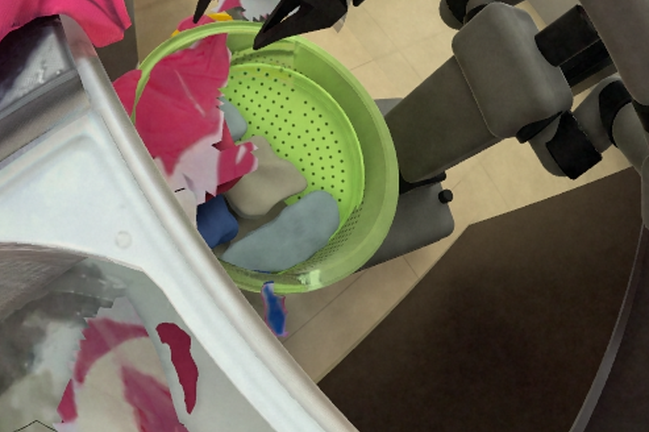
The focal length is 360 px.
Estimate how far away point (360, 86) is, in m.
0.570
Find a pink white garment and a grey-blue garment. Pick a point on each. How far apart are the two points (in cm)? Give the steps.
Pink white garment: pixel (123, 402), depth: about 31.5 cm
Grey-blue garment: pixel (282, 236), depth: about 54.9 cm
Difference in the image plane: about 23.6 cm
Depth difference = 54.9 - 31.5 = 23.4 cm
Straight-line distance = sqrt(difference in the image plane^2 + depth difference^2) = sqrt(23.6^2 + 23.4^2) = 33.2 cm
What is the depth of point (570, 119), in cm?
44.1
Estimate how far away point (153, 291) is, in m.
0.377
